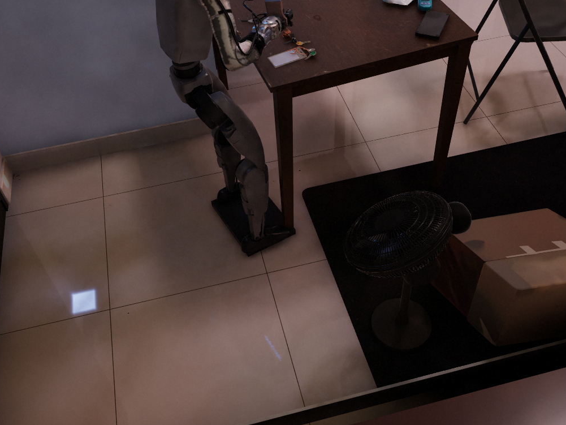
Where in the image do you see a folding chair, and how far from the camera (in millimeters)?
(548, 13), 2642 millimeters

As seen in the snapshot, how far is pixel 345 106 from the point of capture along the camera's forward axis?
118.09 inches

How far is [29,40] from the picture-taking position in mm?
2388

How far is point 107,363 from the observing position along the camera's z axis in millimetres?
2119

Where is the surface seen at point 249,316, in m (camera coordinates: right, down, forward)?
(-0.124, 0.377, 2.215)

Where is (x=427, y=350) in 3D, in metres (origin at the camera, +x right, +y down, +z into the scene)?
(0.494, 0.471, 2.076)

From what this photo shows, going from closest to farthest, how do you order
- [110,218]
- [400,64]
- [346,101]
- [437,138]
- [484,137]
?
[400,64]
[437,138]
[110,218]
[484,137]
[346,101]

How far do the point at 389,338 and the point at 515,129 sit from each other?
1.308 metres

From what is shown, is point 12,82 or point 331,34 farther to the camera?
point 12,82

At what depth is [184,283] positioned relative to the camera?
2.331 meters

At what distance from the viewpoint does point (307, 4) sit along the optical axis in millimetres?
2237

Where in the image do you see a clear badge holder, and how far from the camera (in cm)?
(289,58), 200.1 cm

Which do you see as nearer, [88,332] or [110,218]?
[88,332]

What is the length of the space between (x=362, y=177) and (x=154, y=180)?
3.036 feet

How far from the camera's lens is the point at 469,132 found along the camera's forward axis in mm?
2821

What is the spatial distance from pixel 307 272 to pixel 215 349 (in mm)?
461

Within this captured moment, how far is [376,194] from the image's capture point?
8.461 ft

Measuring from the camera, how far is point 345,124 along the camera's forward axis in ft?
9.546

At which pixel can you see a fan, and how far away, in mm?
(426, 235), 1735 mm

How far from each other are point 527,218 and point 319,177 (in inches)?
37.12
